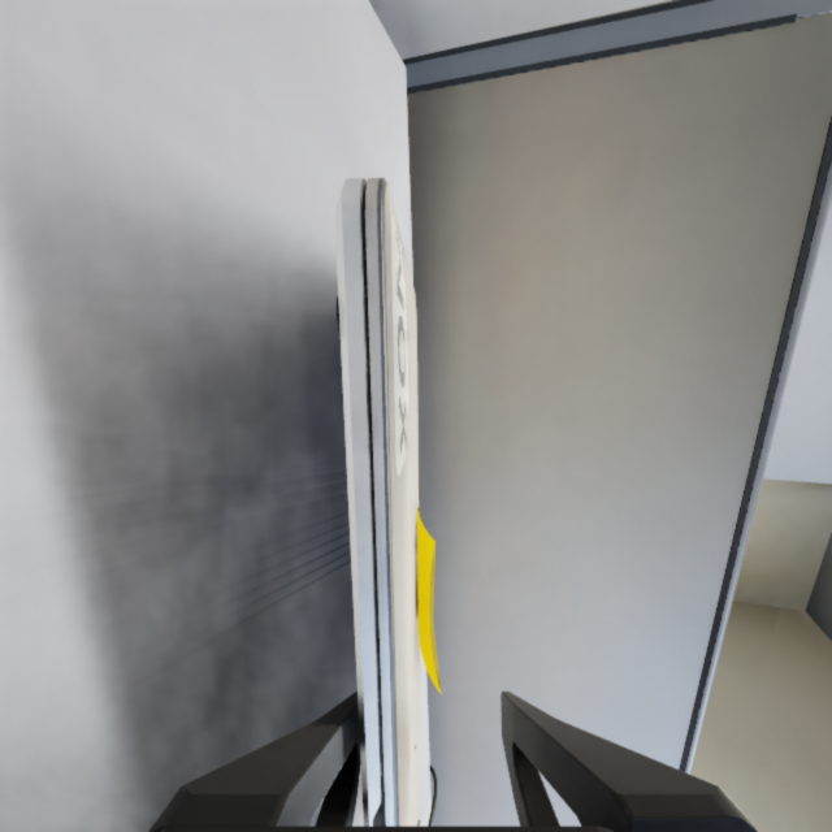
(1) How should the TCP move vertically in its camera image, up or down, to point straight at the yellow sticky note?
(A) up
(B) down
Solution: A
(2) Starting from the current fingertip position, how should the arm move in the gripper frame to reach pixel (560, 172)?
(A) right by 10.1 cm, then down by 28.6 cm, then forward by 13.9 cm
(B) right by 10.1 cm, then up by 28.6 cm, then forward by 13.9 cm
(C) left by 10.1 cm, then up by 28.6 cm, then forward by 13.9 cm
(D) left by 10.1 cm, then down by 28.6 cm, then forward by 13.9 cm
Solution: B
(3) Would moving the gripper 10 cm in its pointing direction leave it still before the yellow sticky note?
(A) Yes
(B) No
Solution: B
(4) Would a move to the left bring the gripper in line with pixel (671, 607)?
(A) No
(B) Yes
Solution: A
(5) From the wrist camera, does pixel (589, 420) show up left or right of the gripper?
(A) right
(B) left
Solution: A
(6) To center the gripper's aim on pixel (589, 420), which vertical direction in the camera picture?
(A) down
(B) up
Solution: B
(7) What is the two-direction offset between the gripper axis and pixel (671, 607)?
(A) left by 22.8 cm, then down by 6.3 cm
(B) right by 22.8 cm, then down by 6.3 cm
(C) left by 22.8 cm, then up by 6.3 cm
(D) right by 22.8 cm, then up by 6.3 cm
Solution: B
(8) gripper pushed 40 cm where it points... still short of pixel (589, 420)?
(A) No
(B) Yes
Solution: A
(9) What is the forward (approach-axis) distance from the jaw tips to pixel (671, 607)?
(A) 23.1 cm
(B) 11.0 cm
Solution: A
